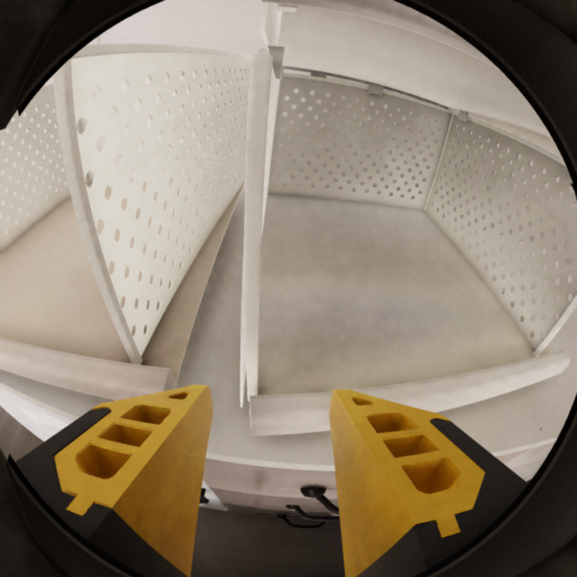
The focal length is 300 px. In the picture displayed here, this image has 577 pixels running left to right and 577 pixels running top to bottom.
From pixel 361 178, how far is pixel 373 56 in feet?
1.061

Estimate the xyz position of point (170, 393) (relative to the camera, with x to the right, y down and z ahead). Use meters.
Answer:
(-0.036, 0.031, 0.080)

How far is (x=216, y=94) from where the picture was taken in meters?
0.250

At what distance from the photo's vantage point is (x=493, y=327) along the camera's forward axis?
0.278 m

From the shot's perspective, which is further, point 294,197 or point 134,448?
point 294,197

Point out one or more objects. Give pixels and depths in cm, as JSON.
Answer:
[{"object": "basket", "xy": [330, 323], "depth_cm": 25.9}]

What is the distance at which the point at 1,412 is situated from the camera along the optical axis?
0.682 m

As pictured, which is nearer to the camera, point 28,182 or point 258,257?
point 258,257

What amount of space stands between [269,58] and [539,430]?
0.374 meters

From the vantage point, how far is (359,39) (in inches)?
5.06

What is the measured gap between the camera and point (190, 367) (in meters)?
0.243

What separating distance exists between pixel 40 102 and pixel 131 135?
1.216ft

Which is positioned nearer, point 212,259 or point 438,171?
point 212,259

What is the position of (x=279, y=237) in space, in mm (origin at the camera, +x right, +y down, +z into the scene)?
(-11, -66, 373)

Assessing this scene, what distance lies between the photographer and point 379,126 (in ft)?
1.413

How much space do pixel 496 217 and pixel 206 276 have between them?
1.242 feet

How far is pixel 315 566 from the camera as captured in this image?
1.794ft

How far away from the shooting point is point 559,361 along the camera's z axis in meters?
0.216
